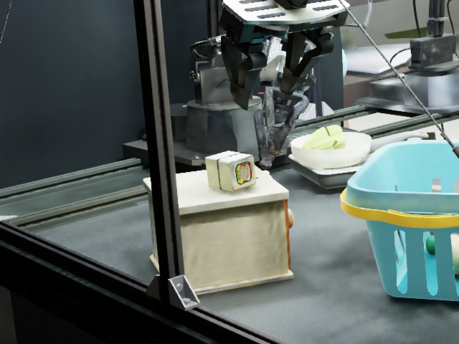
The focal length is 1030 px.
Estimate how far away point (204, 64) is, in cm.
188.3
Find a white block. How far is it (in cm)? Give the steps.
Position in the image: (238, 178)
Opposite edges: (219, 174), (255, 170)
Size in the image = √((255 - 219)² + (174 - 170)²) = 36 px
True size ≈ 4.2 cm
Depth = focal length · true size / size in the image = 1030 · 4.2 / 36 = 120.2 cm
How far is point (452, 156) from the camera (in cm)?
123.9
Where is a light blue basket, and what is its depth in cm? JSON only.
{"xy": [369, 200], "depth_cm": 104.8}
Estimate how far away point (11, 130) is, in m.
1.64
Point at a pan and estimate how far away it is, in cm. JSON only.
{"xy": [322, 157], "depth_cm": 151.0}
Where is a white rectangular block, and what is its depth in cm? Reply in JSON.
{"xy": [209, 166], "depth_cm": 118.3}
